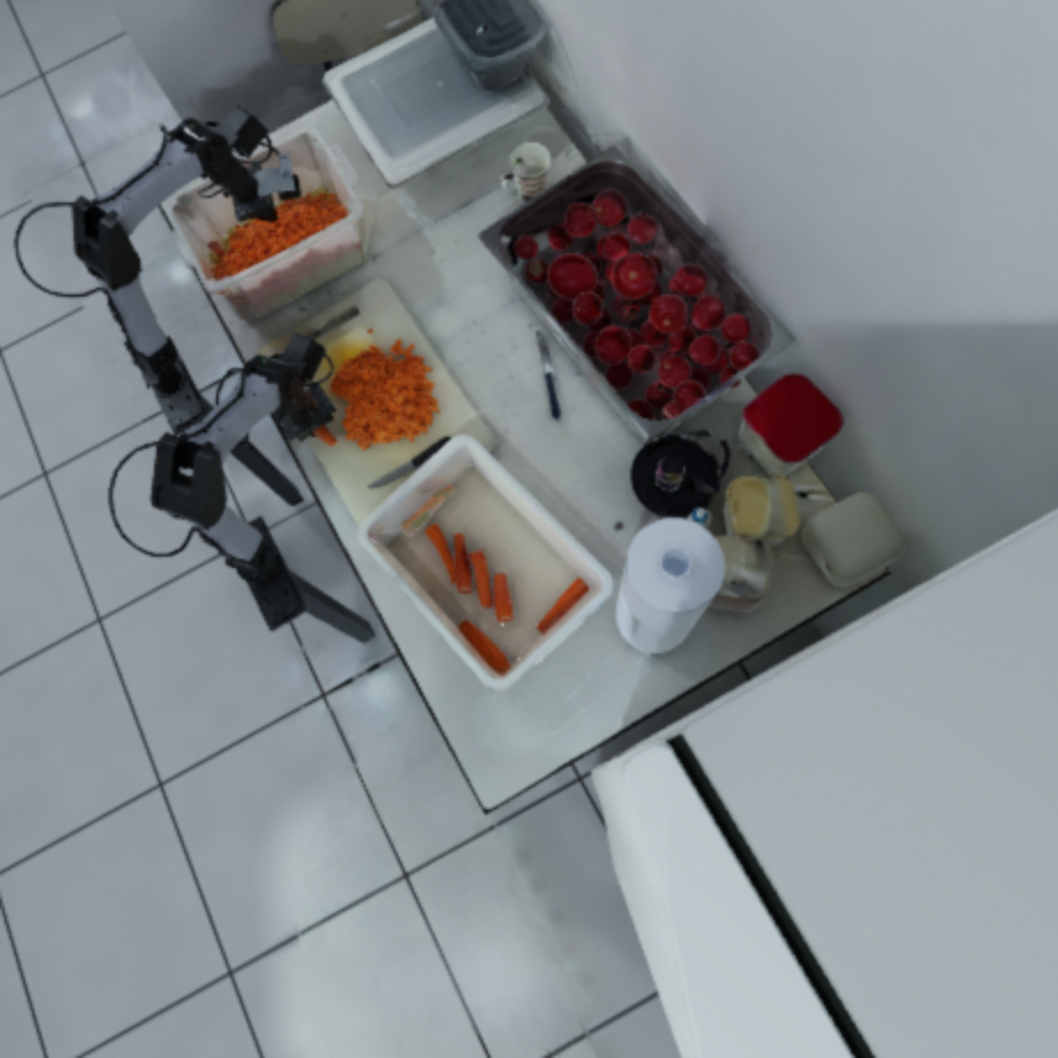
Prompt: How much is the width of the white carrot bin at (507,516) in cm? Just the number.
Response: 28

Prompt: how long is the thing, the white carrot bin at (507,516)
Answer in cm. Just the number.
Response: 40

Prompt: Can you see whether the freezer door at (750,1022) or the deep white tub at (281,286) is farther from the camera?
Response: deep white tub

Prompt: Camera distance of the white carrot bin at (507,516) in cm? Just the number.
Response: 167

